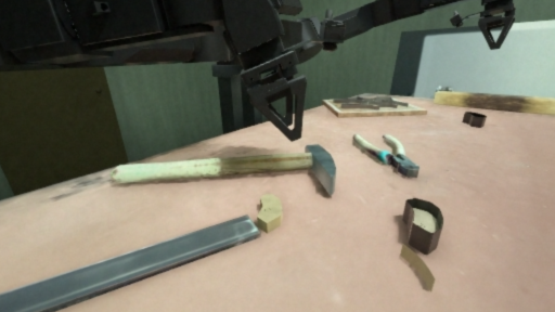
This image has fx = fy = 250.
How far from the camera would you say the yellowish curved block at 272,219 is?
Approx. 249mm.
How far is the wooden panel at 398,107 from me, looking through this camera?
Approx. 723mm.
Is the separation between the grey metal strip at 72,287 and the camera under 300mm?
Yes.
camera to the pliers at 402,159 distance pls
Approx. 381mm.
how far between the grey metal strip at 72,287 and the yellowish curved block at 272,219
Approx. 170mm.
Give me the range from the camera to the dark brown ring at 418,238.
Approx. 222mm.
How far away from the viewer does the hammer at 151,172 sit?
Approx. 337mm.
